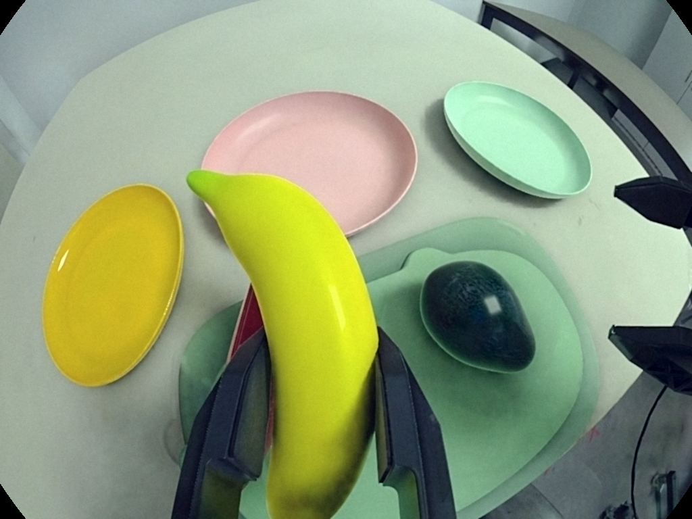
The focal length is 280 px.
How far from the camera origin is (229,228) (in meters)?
0.084

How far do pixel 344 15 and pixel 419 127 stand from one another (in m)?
0.467

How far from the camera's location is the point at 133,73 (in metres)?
0.431

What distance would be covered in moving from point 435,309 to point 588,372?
16.9cm

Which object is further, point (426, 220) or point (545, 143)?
point (545, 143)

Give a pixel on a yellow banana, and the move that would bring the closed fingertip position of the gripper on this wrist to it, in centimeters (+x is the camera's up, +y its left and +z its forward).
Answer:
(331,294), offset (1.6, -0.3, -2.2)

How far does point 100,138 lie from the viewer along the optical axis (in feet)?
1.040

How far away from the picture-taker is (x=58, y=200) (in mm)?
263

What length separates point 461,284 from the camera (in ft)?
0.453

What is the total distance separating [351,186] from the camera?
23.8 centimetres

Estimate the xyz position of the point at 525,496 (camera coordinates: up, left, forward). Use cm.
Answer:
(-31.9, -24.2, 23.2)

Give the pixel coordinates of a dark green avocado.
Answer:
(465,311)

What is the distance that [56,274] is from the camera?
19.3 centimetres

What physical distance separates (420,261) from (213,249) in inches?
6.55

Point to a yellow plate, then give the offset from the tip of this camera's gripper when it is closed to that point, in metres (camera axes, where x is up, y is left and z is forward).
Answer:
[103,285], offset (0.001, 0.222, 0.100)

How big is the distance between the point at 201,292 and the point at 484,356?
0.662 feet

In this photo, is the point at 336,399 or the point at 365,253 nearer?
the point at 336,399

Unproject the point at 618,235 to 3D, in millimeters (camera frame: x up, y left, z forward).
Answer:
(28, -317, 221)

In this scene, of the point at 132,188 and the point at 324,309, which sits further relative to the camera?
the point at 132,188

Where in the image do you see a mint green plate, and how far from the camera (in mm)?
[529, 152], 263 mm

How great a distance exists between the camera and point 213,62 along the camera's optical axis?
0.387 m
